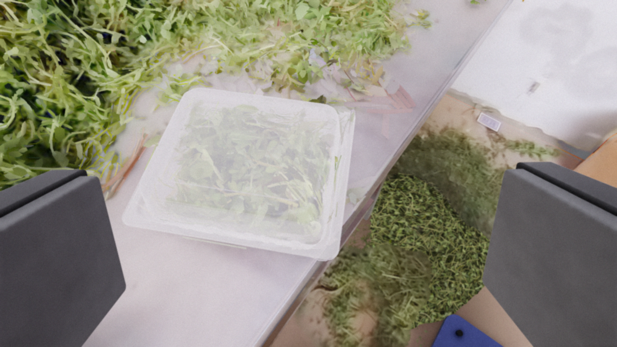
| camera-to-clear plastic container at <270, 200> distance (centimetres) | 18 |
| nearest to cam (the small lavender card at <489, 120>|the spot at <117, 45>) | spot at <117, 45> |
| deeper object, the spot at <135, 83> vs the spot at <458, 207> | spot at <458, 207> |
| range to the spot at <268, 59> (centimetres) | 33 |
| the spot at <63, 21> distance from viewpoint (centimetres) | 30 |
| the spot at <387, 197> camera range (centimetres) | 109 |
| measured depth of the spot at <269, 92> (centimetres) | 30 |
